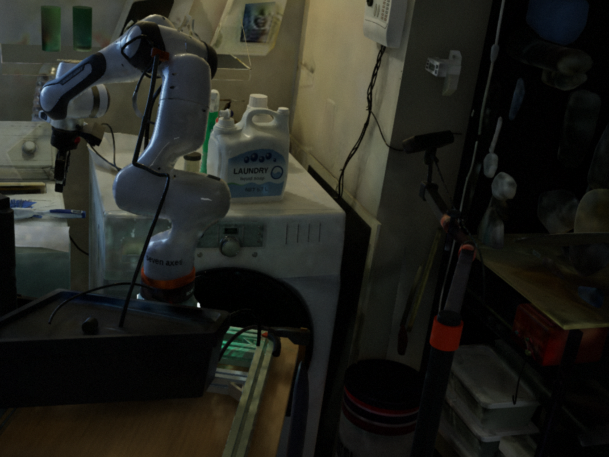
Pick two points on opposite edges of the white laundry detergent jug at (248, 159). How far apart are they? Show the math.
Physical size ≈ 26.1 cm
Endpoints: (248, 109), (248, 202)
Apparent size = 202 − 109 = 93 px
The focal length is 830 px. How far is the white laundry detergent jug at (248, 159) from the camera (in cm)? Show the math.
Distance = focal length × physical size ÷ apparent size = 830 × 26.1 ÷ 93 = 232.9 cm
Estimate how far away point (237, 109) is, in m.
3.151
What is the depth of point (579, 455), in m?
2.272
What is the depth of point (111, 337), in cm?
155.7
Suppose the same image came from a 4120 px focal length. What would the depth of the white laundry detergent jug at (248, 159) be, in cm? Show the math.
Distance = focal length × physical size ÷ apparent size = 4120 × 26.1 ÷ 93 = 1156.3 cm
